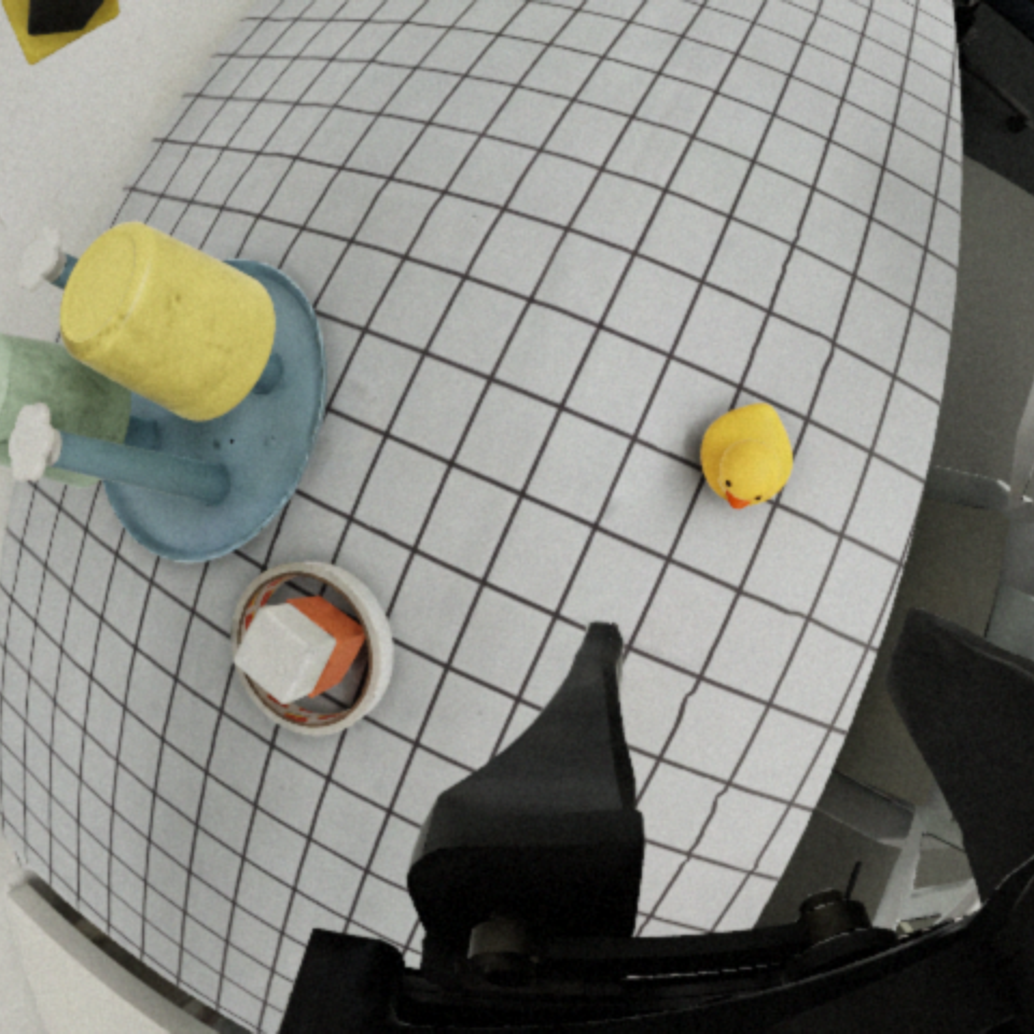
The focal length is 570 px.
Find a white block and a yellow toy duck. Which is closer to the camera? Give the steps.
White block: pixel (274, 653), depth ≈ 21.3 cm
Yellow toy duck: pixel (748, 444), depth ≈ 23.6 cm
Compare the depths: 21.3 < 23.6
Answer: white block
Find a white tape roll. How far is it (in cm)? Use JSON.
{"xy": [309, 722], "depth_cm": 25.5}
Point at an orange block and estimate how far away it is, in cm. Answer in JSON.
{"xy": [345, 649], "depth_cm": 24.9}
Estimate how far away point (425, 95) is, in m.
0.287
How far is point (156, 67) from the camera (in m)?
0.254
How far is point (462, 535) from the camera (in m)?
0.275
